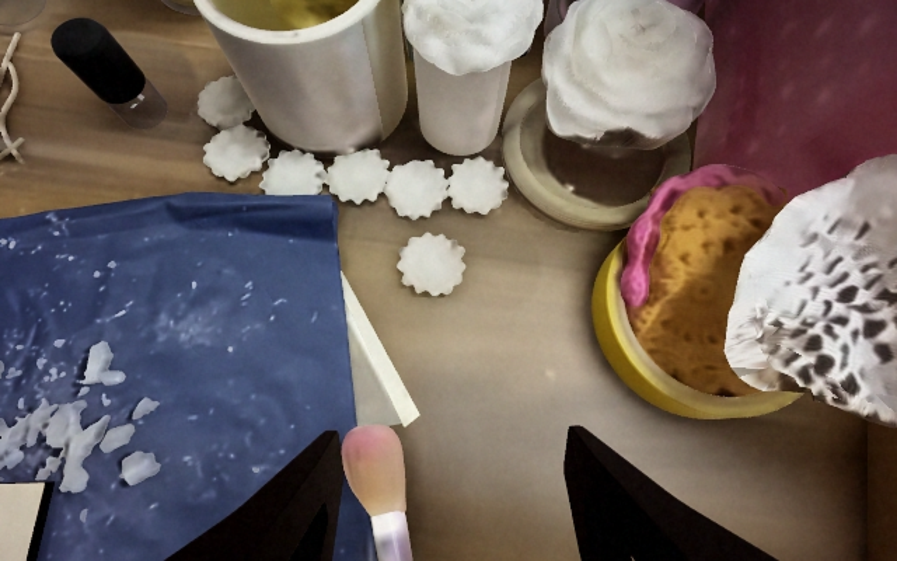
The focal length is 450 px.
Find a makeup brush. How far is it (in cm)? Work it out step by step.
Pixel: (372, 471)
Edge pixels: (356, 495), (404, 491)
Size in pixels = √((404 - 356)² + (495 - 491)²) = 48 px
True size ≈ 1.8 cm
Depth = focal length · true size / size in pixels = 450 · 1.8 / 48 = 16.9 cm
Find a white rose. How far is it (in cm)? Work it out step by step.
Pixel: (630, 94)
Edge pixels: (541, 75), (716, 75)
Size in pixels = 716 - 541 = 175 px
True size ≈ 7.2 cm
Depth = focal length · true size / size in pixels = 450 · 7.2 / 175 = 18.5 cm
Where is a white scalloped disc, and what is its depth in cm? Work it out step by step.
Pixel: (432, 261)
Edge pixels: (400, 258), (463, 269)
Size in pixels = √((463 - 400)² + (269 - 258)²) = 64 px
True size ≈ 2.9 cm
Depth = focal length · true size / size in pixels = 450 · 2.9 / 64 = 20.4 cm
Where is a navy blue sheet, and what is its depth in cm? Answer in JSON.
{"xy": [278, 293], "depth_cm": 20.5}
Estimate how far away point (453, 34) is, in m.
0.163
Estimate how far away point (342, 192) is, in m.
0.219
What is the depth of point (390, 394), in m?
0.191
